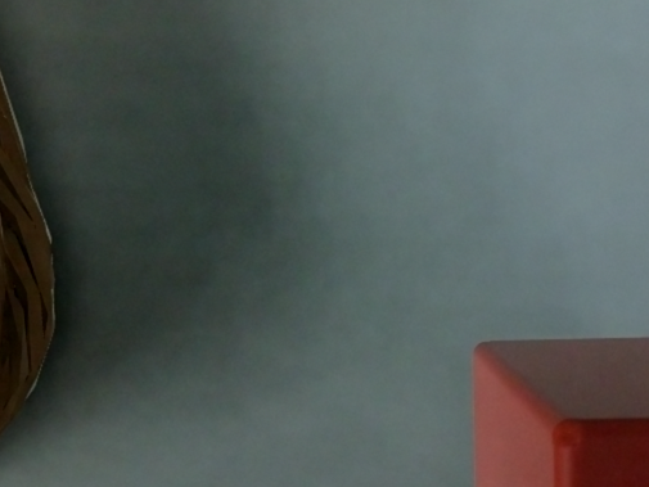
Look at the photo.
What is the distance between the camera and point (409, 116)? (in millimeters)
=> 216 mm
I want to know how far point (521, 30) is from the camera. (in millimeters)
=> 215 mm
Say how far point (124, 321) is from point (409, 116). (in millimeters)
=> 65 mm
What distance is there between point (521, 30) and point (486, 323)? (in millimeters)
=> 54 mm
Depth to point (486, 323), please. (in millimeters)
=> 217 mm
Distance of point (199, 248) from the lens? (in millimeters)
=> 216 mm
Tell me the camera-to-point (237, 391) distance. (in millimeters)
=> 217 mm
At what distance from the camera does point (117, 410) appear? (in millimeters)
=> 217 mm
